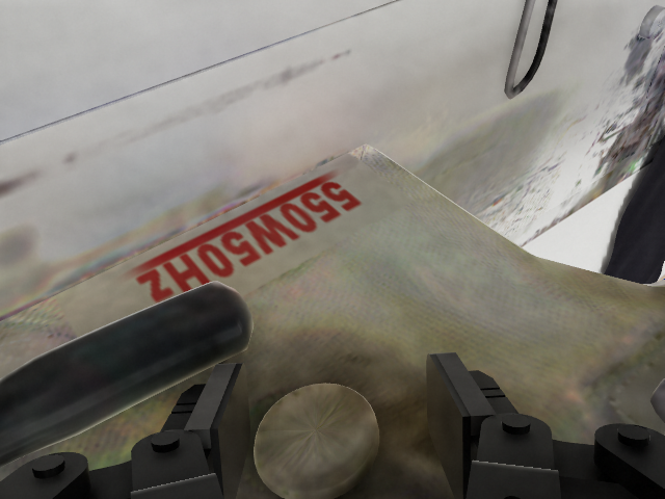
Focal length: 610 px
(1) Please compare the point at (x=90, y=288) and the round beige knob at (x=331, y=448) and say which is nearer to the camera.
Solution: the round beige knob at (x=331, y=448)
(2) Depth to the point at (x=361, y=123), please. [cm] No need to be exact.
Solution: roughly 26 centimeters
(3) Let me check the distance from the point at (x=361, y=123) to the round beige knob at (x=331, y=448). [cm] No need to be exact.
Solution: roughly 15 centimeters
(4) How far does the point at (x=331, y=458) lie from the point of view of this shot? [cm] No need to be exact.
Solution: roughly 15 centimeters
